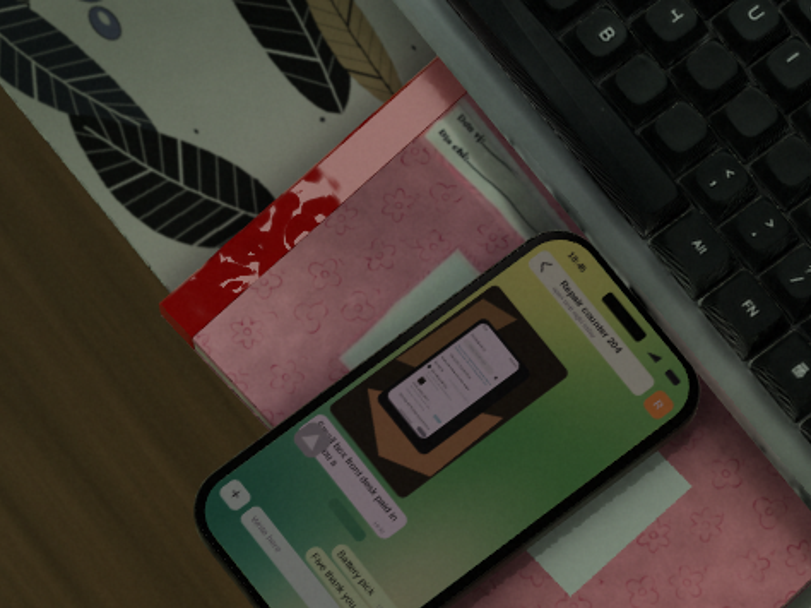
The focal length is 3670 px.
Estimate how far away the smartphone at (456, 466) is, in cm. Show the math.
Real size ≈ 7.4 cm
Edges: (372, 354), (521, 553)
Size in the image = √((521 - 372)² + (553 - 354)²) = 249 px
Depth = focal length · real size / size in the image = 3670 · 7.4 / 249 = 109.1 cm
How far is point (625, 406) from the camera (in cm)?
108.1
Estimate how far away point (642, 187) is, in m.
1.072
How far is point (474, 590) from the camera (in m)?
1.077
